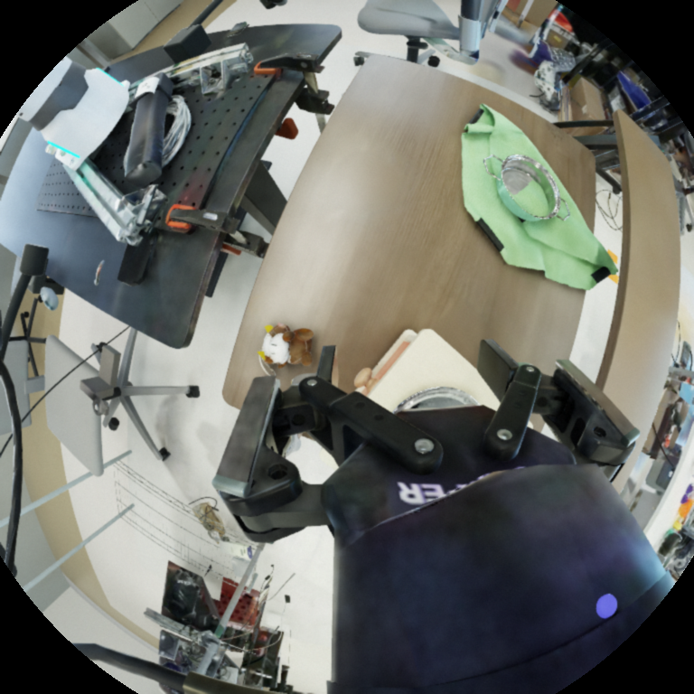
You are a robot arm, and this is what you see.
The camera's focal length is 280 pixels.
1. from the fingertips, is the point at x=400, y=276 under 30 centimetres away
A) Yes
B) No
A
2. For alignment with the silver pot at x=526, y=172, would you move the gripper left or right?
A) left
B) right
B
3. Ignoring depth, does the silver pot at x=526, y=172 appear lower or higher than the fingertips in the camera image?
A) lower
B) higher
B
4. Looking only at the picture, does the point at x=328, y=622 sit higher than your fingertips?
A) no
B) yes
A
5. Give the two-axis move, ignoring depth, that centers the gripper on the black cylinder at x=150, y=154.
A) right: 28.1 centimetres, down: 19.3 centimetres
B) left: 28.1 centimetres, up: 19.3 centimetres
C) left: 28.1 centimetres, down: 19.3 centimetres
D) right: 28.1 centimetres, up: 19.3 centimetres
B
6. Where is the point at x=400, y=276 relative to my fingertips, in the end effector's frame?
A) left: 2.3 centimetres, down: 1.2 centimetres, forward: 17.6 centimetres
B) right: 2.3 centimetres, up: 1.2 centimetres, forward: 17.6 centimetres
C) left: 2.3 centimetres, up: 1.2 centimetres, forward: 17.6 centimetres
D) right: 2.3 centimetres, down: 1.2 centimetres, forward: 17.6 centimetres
B
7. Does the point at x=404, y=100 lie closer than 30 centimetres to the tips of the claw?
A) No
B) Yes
A
